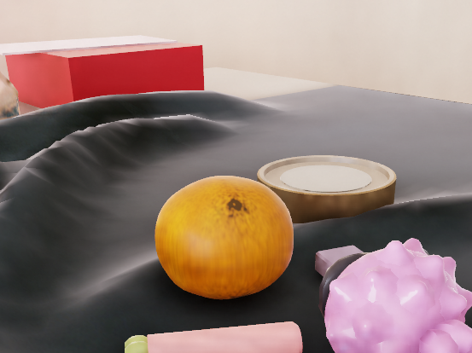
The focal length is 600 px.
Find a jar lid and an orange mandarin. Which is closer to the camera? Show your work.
Jar lid: at (320, 190), depth ≈ 30.2 cm
Orange mandarin: at (223, 257), depth ≈ 21.0 cm
Depths: 21.0 < 30.2
Closer to the camera: orange mandarin
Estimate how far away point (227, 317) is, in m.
0.224
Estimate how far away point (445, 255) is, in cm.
27.0
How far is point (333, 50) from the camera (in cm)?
107.1
